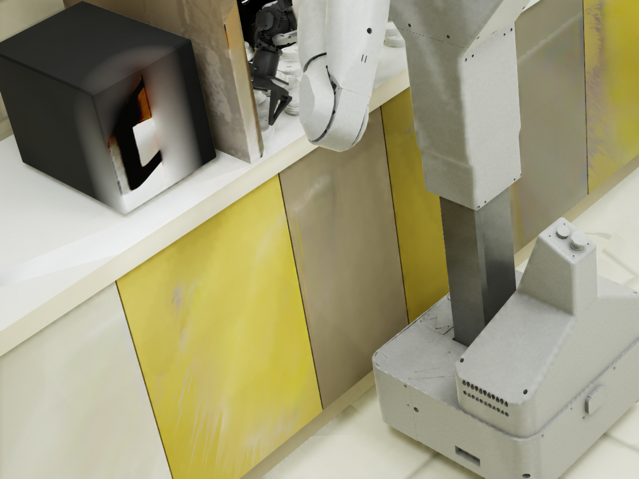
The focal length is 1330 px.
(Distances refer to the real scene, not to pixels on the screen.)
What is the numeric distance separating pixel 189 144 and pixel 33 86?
13.44 inches

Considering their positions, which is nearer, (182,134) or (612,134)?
(182,134)

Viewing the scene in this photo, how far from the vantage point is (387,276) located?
10.974 feet

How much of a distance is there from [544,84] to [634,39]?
0.43 metres

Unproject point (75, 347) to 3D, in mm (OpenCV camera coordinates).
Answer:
(-489, 216, 2663)

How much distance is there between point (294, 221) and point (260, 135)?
262 millimetres

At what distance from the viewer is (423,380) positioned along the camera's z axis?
317.8 centimetres

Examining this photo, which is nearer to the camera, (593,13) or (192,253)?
(192,253)

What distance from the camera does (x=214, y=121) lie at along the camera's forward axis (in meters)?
2.87

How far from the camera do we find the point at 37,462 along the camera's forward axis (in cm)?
269.4

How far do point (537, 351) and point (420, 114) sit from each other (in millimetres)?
587

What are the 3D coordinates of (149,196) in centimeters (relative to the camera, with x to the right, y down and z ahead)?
(-35.4, -9.0, 276.1)

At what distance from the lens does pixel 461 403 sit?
306.8 cm

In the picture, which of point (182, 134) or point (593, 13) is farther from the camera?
point (593, 13)

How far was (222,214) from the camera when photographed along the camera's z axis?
2842 millimetres

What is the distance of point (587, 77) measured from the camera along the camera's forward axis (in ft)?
12.19

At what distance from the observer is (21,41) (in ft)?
9.21
